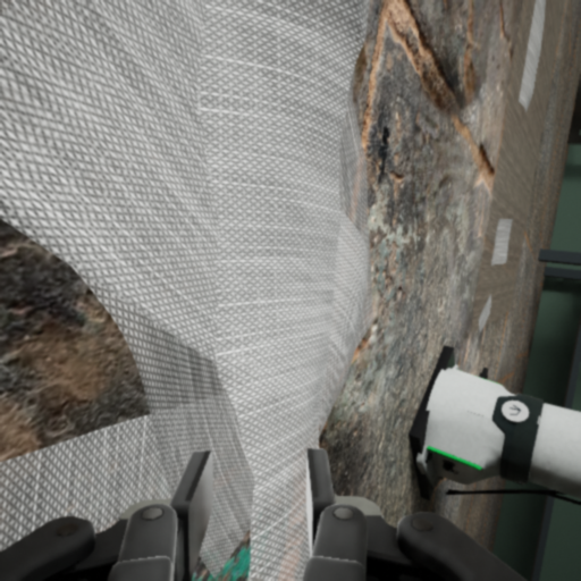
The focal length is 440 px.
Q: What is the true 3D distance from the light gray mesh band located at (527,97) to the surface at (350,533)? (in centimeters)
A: 106.7 centimetres
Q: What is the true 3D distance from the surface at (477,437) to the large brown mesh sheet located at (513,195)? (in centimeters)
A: 67.5 centimetres
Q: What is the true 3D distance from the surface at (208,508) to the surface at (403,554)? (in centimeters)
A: 7.1 centimetres
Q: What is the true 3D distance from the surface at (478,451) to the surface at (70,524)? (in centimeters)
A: 61.1 centimetres
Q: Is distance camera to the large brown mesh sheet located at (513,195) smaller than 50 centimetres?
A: no
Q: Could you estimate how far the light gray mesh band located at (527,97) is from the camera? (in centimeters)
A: 92.7 centimetres
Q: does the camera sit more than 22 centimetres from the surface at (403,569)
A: no
